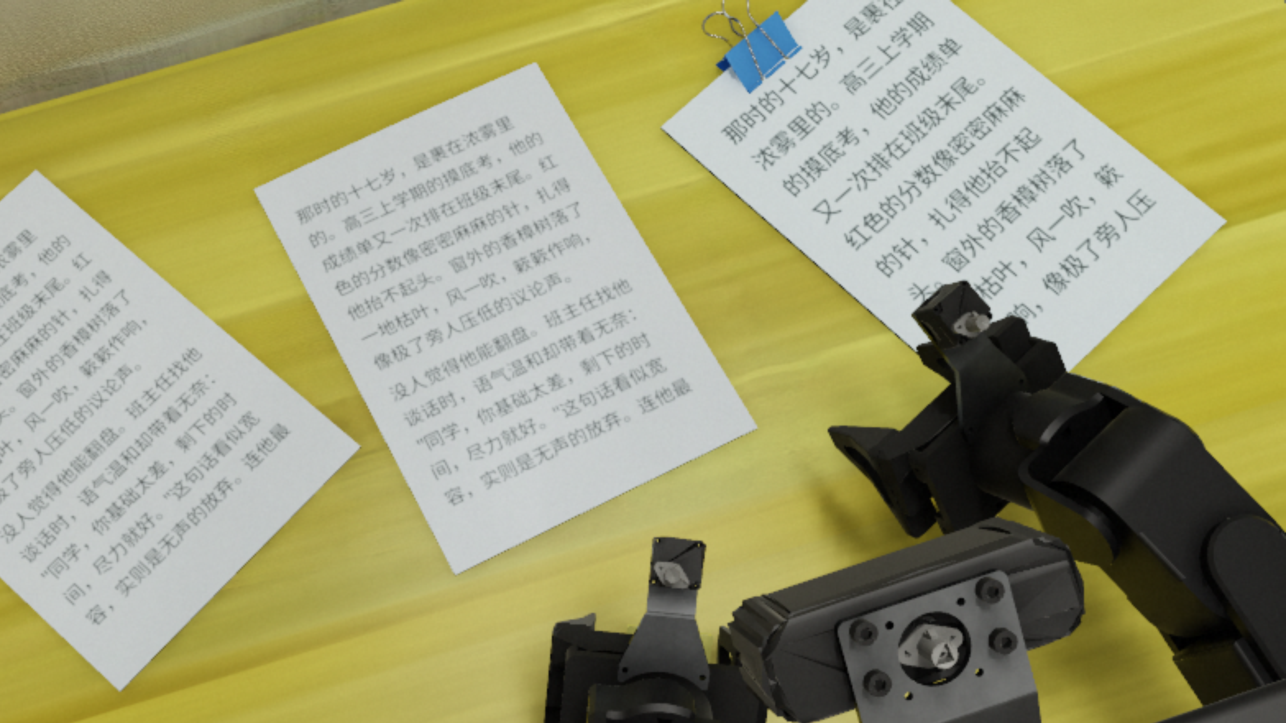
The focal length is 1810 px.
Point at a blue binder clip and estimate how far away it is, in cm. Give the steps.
Pixel: (769, 33)
Edges: (716, 65), (777, 11)
Span in the image = sqrt((777 - 716)^2 + (65 - 11)^2) = 81 px
Real span: about 5.3 cm
Distance from the camera = focal length * real span / span in the image = 1810 * 5.3 / 81 = 118.4 cm
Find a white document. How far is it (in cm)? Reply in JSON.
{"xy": [112, 518], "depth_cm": 110.5}
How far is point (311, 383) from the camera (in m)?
1.133
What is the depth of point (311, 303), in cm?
115.3
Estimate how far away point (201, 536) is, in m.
1.099
